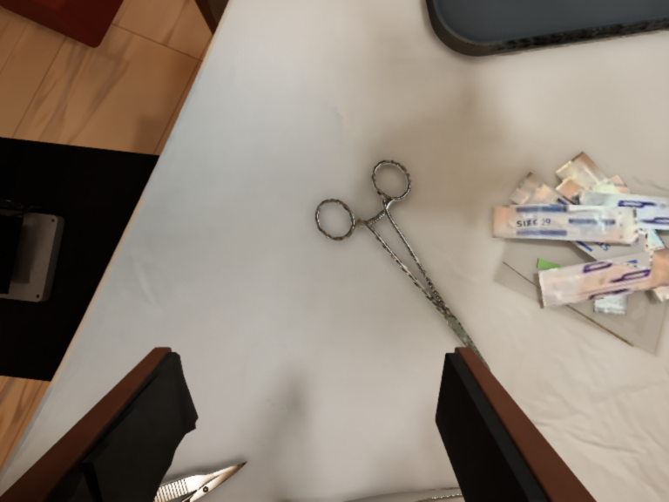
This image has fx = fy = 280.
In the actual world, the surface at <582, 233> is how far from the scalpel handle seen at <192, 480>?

That's roughly 30.6 centimetres.

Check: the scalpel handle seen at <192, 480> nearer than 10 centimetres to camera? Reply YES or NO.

NO

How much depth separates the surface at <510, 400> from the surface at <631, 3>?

I'd say 15.4 centimetres.

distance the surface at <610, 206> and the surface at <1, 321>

Looks like 93.1 centimetres.

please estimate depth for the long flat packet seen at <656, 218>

Looks like 19.5 centimetres.

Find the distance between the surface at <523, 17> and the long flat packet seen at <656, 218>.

I'd say 17.4 centimetres.

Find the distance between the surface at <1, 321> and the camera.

55.2 centimetres or so.

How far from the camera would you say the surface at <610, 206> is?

The surface at <610, 206> sits about 19.6 centimetres away.

